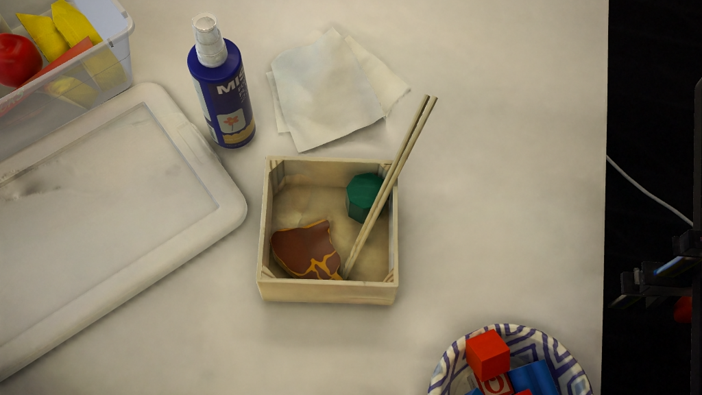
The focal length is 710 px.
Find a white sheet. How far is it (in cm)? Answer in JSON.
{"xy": [307, 93], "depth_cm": 77.3}
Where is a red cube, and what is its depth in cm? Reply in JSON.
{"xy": [489, 362], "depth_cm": 63.2}
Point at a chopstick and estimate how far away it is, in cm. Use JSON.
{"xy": [379, 197], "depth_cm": 69.6}
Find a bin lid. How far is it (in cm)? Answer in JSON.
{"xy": [112, 206], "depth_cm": 73.6}
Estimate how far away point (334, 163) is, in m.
0.706
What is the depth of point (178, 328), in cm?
69.5
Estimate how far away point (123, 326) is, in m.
0.694
